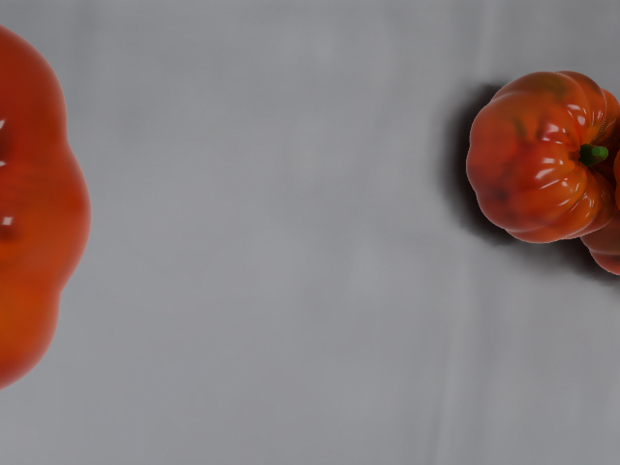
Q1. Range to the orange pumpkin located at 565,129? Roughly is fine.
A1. 40cm

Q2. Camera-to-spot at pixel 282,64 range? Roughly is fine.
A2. 39cm

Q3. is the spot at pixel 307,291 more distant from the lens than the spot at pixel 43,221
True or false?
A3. true

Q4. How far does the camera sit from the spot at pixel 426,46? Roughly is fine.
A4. 44cm

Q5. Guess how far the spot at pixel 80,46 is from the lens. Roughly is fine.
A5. 34cm

